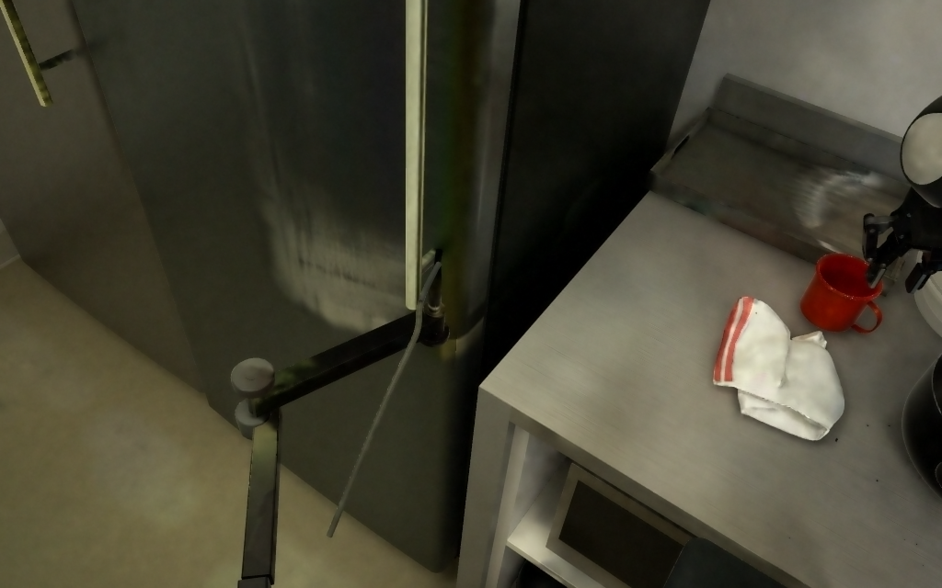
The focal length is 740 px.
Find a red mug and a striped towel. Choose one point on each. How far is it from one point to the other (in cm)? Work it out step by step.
Red mug: pixel (837, 302), depth: about 102.8 cm
Striped towel: pixel (804, 382), depth: about 97.3 cm
Difference across the image: about 12.7 cm
Depth difference = 102.8 - 97.3 = 5.5 cm
Distance = sqrt(difference across the image^2 + depth difference^2) = sqrt(12.7^2 + 5.5^2) = 13.8 cm
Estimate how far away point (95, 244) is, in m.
1.72
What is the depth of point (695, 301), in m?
1.10
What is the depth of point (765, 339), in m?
1.02
